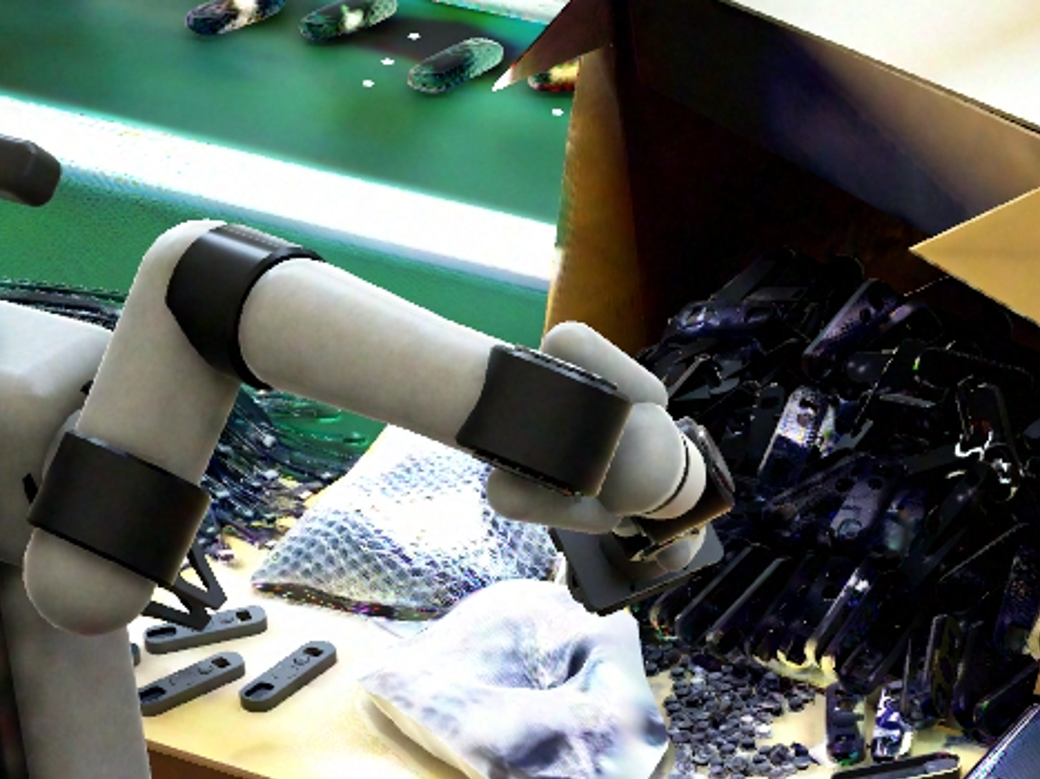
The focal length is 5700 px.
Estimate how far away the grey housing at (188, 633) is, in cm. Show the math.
Actual size ≈ 9.2 cm
Endpoints: (143, 643), (267, 617)
Size in the image = sqrt((267 - 143)^2 + (643 - 617)^2) = 127 px
Depth = focal length * actual size / size in the image = 5700 * 9.2 / 127 = 412.9 cm
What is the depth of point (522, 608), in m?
4.023
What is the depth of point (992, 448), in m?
4.011
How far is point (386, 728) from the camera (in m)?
4.001
